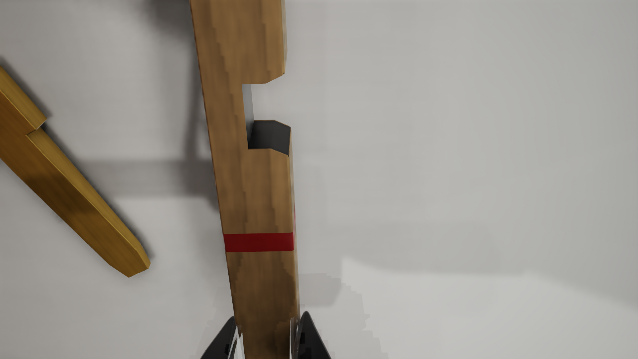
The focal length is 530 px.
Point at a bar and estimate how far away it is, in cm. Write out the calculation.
Pixel: (261, 218)
Opposite edges: (214, 180), (293, 176)
Span in pixels = √((293 - 214)² + (180 - 176)²) = 79 px
Physical span ≈ 1.3 cm
Distance = focal length · physical span / span in pixels = 530 · 1.3 / 79 = 8.7 cm
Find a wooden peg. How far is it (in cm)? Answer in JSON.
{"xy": [47, 175], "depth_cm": 12.7}
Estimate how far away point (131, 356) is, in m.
0.17
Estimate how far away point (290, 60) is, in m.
0.12
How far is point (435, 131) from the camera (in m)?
0.13
